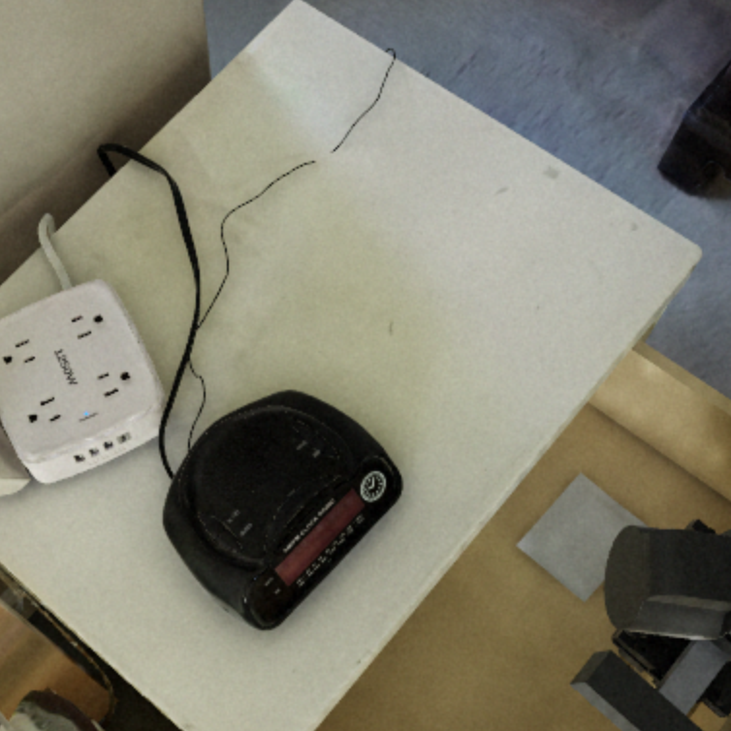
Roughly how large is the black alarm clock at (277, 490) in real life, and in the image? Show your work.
Actual span ≈ 13.6 cm
Edge pixels: (194, 579), (348, 415)
Span in pixels = sqrt((348 - 194)^2 + (579 - 415)^2) = 225 px
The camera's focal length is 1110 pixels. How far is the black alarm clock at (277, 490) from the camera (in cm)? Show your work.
Depth = focal length * actual span / span in pixels = 1110 * 13.6 / 225 = 67.1 cm
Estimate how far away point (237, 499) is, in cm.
65.1
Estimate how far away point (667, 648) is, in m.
0.68
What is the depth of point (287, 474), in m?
0.65
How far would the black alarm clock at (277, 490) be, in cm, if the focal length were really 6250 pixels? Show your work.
Depth = focal length * actual span / span in pixels = 6250 * 13.6 / 225 = 377.8 cm
